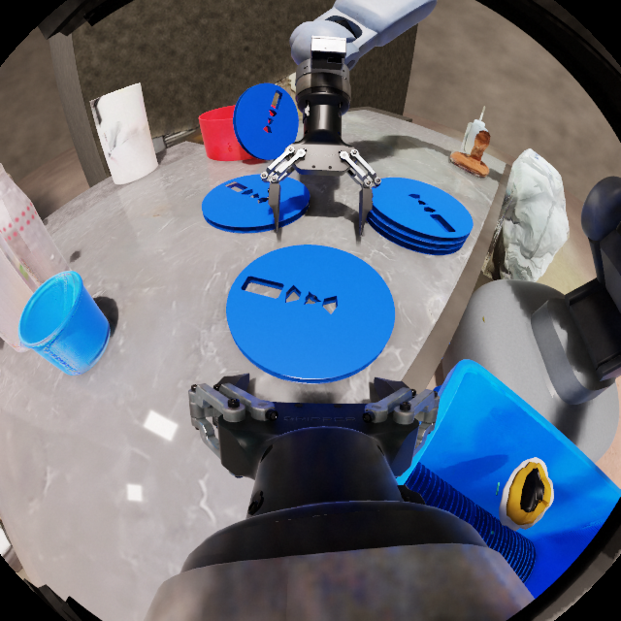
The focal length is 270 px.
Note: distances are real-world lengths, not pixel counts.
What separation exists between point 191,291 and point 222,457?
0.233m

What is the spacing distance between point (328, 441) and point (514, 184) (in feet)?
3.532

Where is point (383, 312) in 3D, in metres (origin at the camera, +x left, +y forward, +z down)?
(-0.076, 0.274, 0.003)

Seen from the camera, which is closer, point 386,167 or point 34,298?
point 34,298

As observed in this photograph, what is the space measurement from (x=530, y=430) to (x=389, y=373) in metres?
0.257

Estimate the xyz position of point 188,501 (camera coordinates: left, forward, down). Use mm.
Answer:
(98, 167, 154)

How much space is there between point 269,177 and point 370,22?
0.287m

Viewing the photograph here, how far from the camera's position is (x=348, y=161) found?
11.47 inches

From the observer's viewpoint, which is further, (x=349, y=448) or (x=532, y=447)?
(x=532, y=447)

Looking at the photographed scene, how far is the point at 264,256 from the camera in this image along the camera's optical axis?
31.8 centimetres

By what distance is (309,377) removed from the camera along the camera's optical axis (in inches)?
9.00

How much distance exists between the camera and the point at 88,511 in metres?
0.139

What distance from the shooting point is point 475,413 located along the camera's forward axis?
32.5 centimetres

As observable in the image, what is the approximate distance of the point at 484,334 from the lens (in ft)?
1.618

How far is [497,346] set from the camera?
462 mm

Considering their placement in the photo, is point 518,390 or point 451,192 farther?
point 451,192

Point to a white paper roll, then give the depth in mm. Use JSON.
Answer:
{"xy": [130, 124], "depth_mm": 398}

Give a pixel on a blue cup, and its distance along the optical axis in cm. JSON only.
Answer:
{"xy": [61, 320], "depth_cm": 23.9}

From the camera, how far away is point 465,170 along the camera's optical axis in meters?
0.591
